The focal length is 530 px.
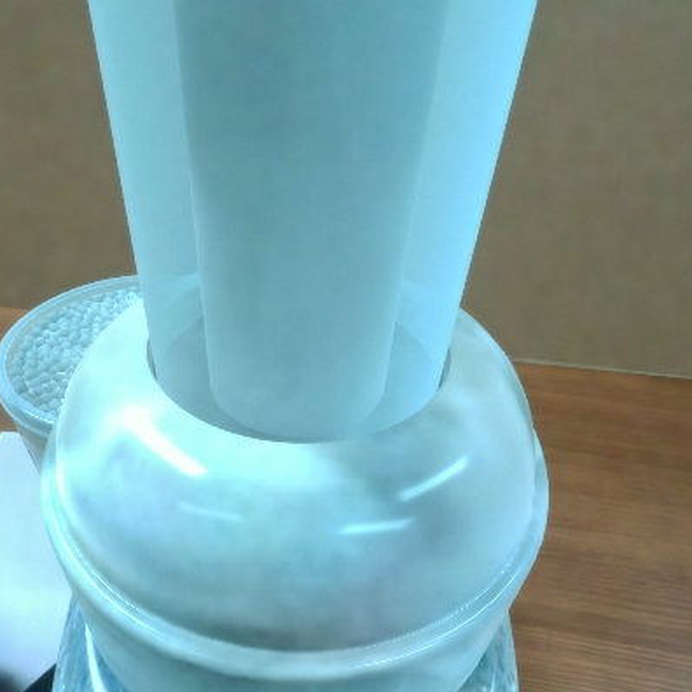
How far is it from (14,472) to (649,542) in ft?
1.12

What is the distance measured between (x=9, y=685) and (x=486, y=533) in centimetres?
17.8

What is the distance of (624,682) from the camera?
255 mm

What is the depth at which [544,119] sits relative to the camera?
35.1 cm

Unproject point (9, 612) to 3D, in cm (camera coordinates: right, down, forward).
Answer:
(-11.1, 8.8, 15.8)

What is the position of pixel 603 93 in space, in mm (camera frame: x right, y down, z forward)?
(150, -147, 342)

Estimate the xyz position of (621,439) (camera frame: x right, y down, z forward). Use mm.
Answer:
(192, 69, 394)

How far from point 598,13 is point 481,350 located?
35.4 cm

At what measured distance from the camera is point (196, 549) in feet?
0.09

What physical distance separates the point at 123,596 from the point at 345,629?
0.046 ft

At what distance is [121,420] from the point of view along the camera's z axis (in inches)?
1.27

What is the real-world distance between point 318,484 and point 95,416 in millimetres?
16

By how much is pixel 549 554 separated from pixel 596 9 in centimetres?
30.3

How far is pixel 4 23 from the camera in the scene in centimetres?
33.1

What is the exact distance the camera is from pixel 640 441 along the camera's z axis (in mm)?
394

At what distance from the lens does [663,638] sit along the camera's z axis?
275 millimetres

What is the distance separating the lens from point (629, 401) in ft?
1.41

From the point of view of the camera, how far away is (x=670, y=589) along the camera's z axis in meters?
0.30
